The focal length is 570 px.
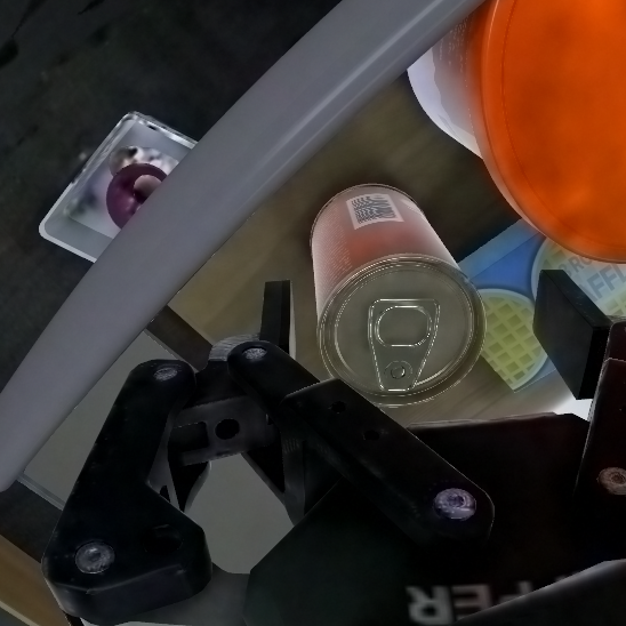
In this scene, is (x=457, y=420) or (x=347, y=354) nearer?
(x=457, y=420)

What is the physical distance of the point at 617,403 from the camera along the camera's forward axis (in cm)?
8.9

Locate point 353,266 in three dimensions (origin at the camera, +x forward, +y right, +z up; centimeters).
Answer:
(17.0, 1.2, 1.4)

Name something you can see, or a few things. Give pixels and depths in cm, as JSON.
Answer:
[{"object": "red can", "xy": [402, 329], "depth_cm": 17.7}]

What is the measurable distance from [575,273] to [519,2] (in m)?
0.15

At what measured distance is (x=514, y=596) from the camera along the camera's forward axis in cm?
6.5

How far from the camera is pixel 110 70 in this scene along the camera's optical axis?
1.14 metres

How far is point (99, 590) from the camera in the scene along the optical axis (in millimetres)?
66

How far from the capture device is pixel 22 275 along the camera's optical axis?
1.35 meters

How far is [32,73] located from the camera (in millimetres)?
1124

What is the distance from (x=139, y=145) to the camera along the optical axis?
3.849ft

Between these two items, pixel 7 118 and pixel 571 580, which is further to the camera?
pixel 7 118

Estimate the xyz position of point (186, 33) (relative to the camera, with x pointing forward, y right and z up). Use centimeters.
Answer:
(110.9, -27.2, 60.1)

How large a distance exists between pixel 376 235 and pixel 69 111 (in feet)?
4.03

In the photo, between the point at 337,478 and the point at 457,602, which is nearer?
the point at 457,602

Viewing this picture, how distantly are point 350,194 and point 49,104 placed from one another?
1.20 meters

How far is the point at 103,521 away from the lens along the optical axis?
77 mm
